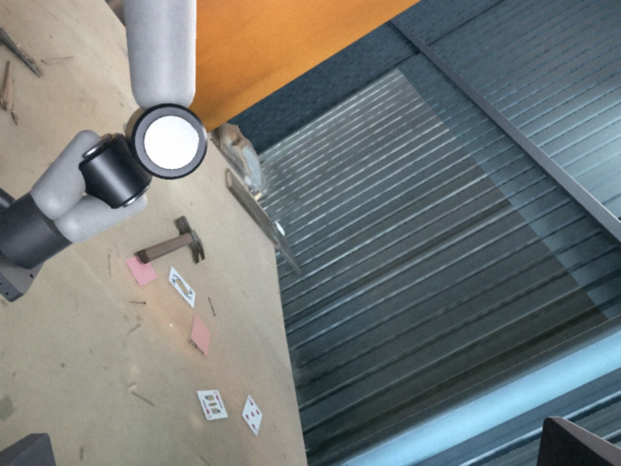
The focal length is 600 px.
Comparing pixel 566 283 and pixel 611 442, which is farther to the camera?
pixel 566 283

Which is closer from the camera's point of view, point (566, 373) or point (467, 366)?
point (566, 373)

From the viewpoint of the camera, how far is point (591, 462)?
0.301ft

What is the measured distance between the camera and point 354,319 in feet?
6.697

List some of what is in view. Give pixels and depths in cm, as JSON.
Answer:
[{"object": "jack playing card", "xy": [173, 275], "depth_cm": 128.6}, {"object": "long thin board", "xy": [234, 186], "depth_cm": 206.0}, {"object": "pink playing card", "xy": [200, 334], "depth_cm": 125.9}, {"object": "wooden splinter", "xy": [5, 99], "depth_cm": 102.7}]

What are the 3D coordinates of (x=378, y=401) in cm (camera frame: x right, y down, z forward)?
(19.6, 48.8, 174.1)

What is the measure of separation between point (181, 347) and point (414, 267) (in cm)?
110.2

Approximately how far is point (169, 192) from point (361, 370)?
811 millimetres

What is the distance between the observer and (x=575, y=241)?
1.785 meters

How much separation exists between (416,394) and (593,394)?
0.464 m

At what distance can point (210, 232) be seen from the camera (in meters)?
1.651

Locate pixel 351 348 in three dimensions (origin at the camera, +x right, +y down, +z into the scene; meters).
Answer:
(0.133, 0.375, 1.953)

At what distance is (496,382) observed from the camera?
1445mm

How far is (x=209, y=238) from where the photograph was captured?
1616mm

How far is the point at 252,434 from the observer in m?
1.245

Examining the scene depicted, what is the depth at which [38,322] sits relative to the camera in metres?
0.822

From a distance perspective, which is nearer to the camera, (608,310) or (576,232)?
(608,310)

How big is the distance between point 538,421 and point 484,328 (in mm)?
339
